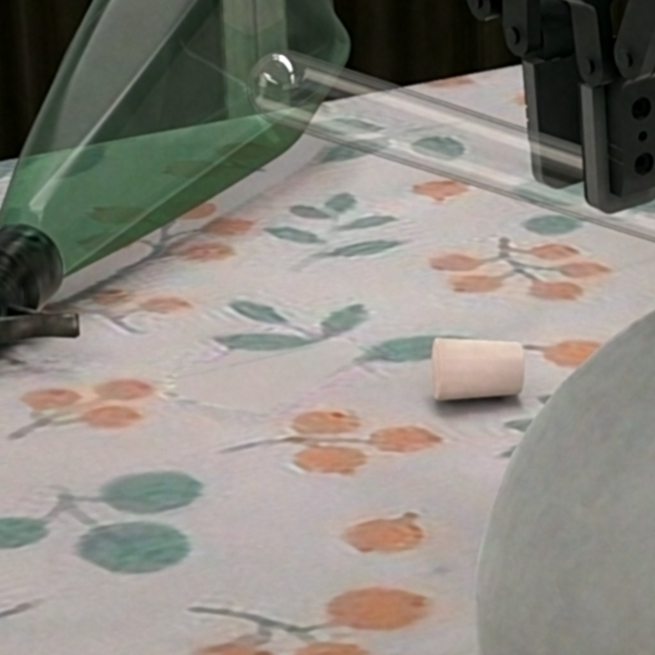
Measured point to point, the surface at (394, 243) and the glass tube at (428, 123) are 30.8 centimeters apart.
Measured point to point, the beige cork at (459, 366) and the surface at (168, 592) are 15.2 centimeters apart.
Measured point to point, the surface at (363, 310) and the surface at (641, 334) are 71.3 centimeters apart.
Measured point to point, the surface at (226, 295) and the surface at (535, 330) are 11.4 centimeters apart.
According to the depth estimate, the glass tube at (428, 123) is 84.3 centimeters from the camera.
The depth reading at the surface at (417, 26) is 181.5 centimeters.
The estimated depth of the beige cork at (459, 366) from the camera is 98.5 centimeters.
